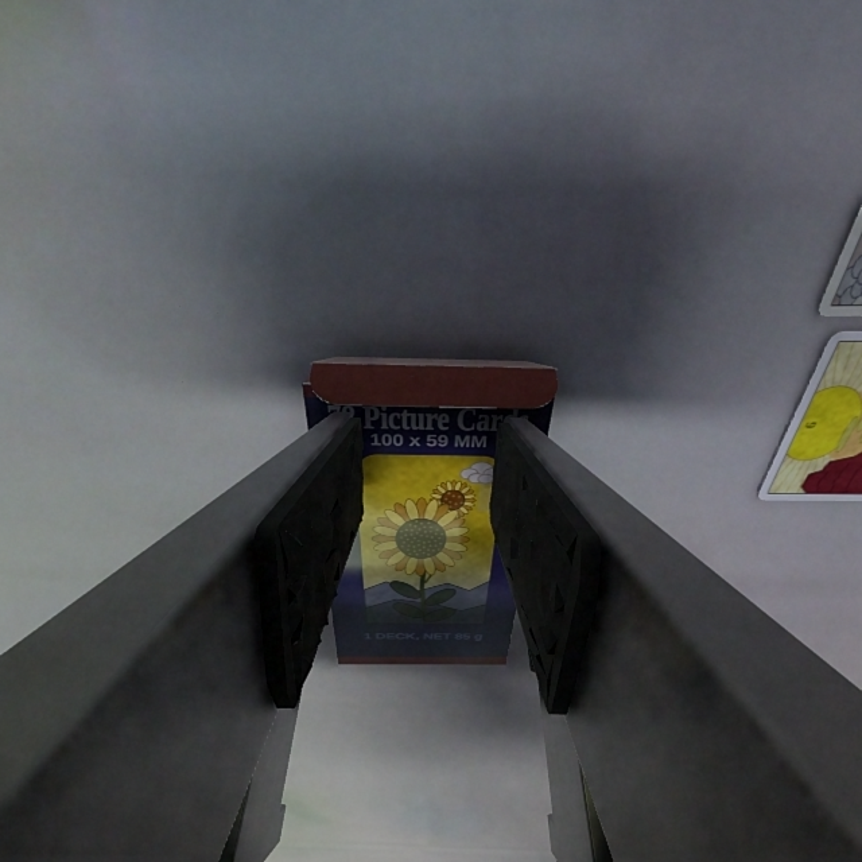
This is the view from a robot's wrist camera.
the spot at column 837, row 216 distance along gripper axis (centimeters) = 3.0
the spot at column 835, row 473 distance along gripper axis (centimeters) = 3.8
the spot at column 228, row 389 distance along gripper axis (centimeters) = 4.1
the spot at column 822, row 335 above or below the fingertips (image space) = above
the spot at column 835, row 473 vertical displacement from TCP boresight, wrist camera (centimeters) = down: 1.7
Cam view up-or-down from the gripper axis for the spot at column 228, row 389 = up
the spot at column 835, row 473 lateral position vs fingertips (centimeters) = right: 13.9
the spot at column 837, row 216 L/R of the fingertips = right
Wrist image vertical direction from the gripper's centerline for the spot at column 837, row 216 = up
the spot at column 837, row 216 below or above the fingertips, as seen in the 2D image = above
